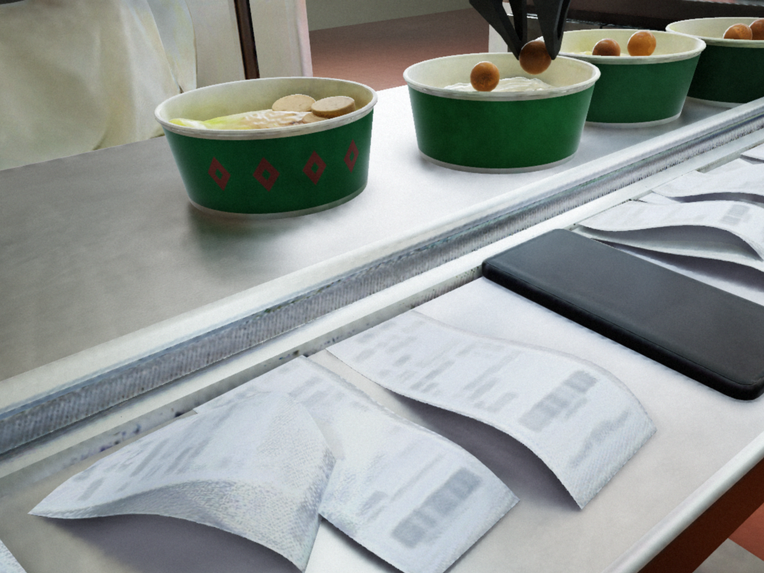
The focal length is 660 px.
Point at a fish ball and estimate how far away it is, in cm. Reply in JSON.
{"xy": [533, 60], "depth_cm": 52.8}
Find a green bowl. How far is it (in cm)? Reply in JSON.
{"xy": [499, 131], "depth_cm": 50.9}
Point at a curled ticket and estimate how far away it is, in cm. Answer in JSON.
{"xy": [407, 470], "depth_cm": 24.5}
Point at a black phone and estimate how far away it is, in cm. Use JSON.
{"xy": [584, 283], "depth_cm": 35.8}
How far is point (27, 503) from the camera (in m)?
0.24
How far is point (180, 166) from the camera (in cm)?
47.4
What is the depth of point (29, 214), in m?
0.49
